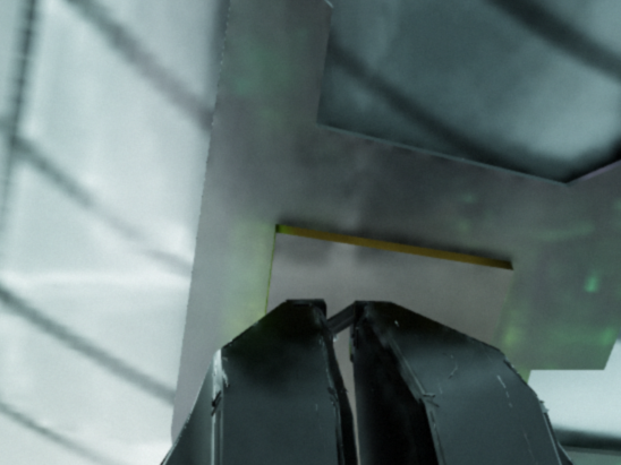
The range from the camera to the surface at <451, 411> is 7.0cm.
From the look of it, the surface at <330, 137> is 10.4cm from the camera.
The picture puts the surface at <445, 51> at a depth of 10.3cm.
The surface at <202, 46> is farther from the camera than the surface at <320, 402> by 3.1cm.
